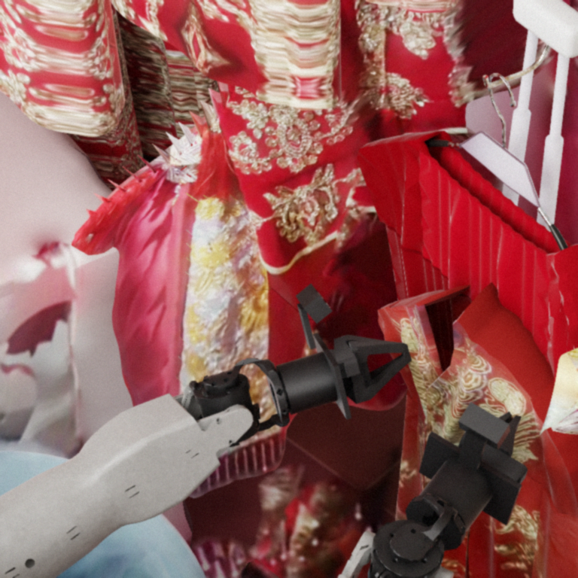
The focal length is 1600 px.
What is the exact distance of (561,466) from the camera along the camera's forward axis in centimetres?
159.1

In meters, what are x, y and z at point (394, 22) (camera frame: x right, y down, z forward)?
(0.113, -0.285, 1.718)

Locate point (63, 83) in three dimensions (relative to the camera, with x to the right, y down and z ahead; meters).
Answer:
(-0.215, -0.195, 1.526)

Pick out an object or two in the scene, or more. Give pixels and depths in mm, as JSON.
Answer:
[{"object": "pink red satin skirt", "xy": [142, 219], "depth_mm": 1901}, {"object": "rounded block", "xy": [537, 13], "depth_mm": 1509}]

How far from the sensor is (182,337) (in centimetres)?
196.8

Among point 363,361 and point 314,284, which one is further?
point 314,284

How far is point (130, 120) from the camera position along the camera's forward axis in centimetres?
291.1

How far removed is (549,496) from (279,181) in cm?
44.4

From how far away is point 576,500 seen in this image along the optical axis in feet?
5.31

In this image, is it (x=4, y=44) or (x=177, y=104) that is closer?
(x=4, y=44)

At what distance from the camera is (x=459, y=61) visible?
1758 millimetres

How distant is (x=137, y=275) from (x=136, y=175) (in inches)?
6.64

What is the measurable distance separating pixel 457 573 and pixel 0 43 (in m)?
0.81

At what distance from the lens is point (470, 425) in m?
1.50

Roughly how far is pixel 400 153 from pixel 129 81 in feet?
4.65

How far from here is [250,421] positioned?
172.9 centimetres

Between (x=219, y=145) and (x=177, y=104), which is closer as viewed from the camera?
(x=219, y=145)

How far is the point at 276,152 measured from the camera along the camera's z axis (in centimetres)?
173.2
